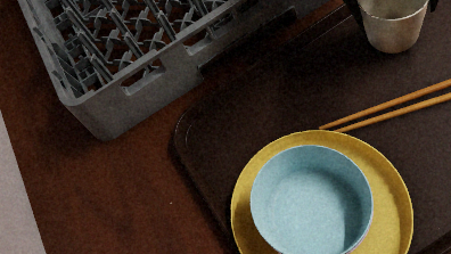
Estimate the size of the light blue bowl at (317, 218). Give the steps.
Actual span ≈ 11.9 cm
Opposite edges: (269, 244), (352, 161)
Apparent span = sqrt((352 - 269)^2 + (244 - 161)^2) = 117 px
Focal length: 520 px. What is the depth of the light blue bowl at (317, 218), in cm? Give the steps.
Depth = focal length * actual span / apparent span = 520 * 11.9 / 117 = 52.9 cm
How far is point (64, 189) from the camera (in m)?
0.705
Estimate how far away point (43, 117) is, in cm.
78.4
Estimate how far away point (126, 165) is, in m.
0.690
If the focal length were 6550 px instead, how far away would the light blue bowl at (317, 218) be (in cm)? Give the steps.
Depth = focal length * actual span / apparent span = 6550 * 11.9 / 117 = 666.2 cm
